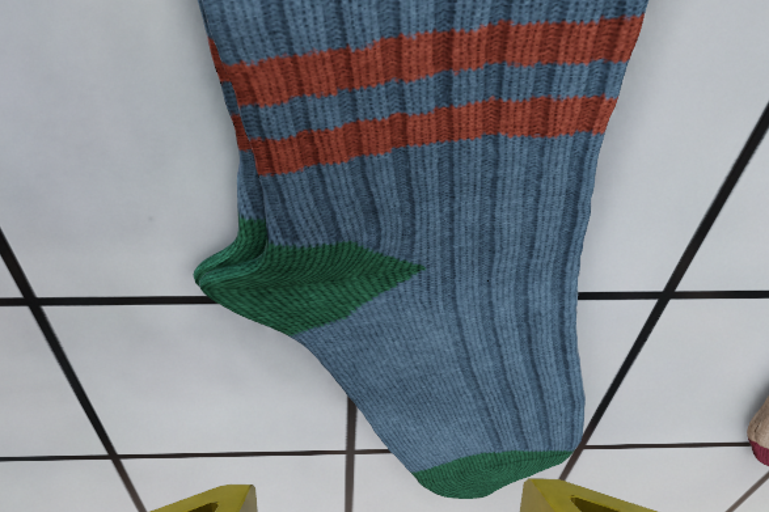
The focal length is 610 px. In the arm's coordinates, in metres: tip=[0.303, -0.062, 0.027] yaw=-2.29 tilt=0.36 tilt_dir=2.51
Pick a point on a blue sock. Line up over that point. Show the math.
Blue sock: pixel (404, 118)
Where the gripper would land: (369, 211)
Gap right in the picture ≈ 0.008 m
Gap up in the picture ≈ 0.027 m
Picture right, in the arm's axes = (cos(yaw), sin(yaw)) = (cos(-2.29), sin(-2.29)) = (-0.659, -0.752)
Picture up, in the arm's axes = (-sin(yaw), cos(yaw)) = (0.752, -0.659)
Move = gap right × picture right + gap up × picture up = 0.008 × (-0.659, -0.752) + 0.027 × (0.752, -0.659) = (0.015, -0.024) m
Goal = tip + move = (0.303, -0.062) + (0.015, -0.024) = (0.318, -0.086) m
Length of the move = √(0.015² + (-0.024)²) = 0.028 m
Lined up before the move (within 0.02 m)? 0.028 ≥ 0.02, so no
